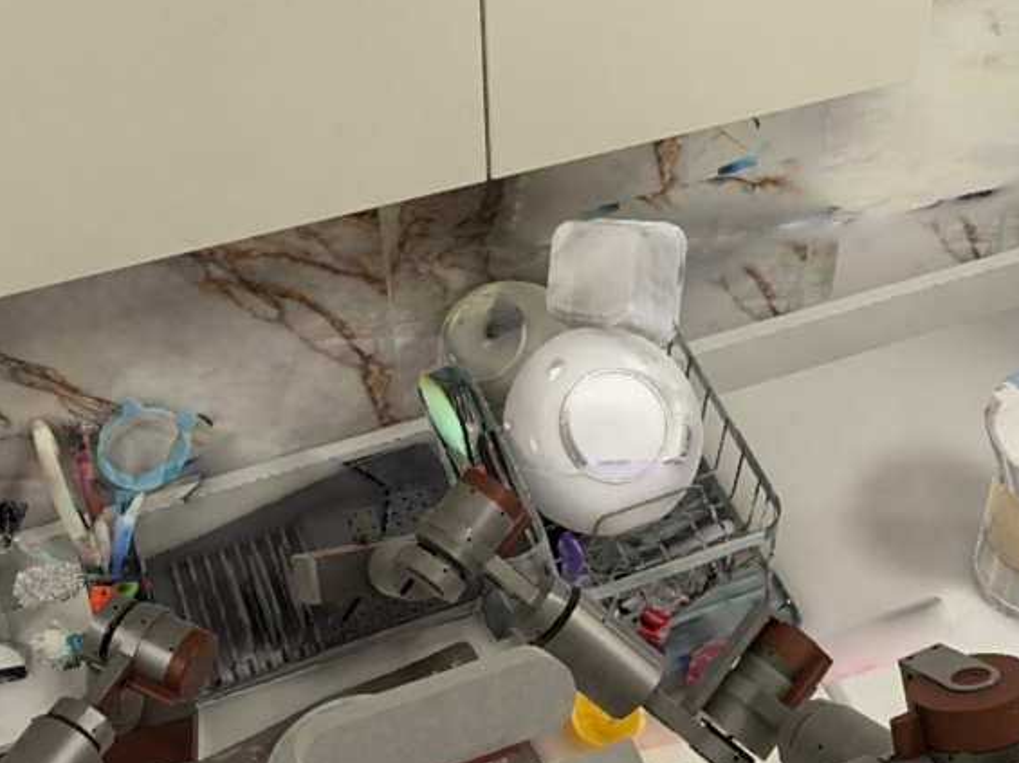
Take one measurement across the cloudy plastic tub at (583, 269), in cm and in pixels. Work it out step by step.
Physical size ≈ 12.5 cm
Opposite edges: (609, 331), (622, 220)
Apparent size = sqrt((622 - 609)^2 + (331 - 220)^2) = 112 px
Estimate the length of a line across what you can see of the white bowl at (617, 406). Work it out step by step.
Physical size ≈ 20.8 cm
Opposite edges: (556, 335), (641, 503)
Apparent size = sqrt((641 - 556)^2 + (503 - 335)^2) = 188 px
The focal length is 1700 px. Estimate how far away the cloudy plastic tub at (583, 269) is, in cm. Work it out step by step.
Depth = focal length * physical size / apparent size = 1700 * 12.5 / 112 = 189.7 cm
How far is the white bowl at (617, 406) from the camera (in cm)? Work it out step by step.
Depth = focal length * physical size / apparent size = 1700 * 20.8 / 188 = 188.1 cm
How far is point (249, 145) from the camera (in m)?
1.399
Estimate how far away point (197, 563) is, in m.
2.064
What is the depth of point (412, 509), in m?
2.110
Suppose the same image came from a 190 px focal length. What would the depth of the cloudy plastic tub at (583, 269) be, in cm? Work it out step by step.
Depth = focal length * physical size / apparent size = 190 * 12.5 / 112 = 21.2 cm
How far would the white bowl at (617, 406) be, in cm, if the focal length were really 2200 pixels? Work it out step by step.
Depth = focal length * physical size / apparent size = 2200 * 20.8 / 188 = 243.4 cm
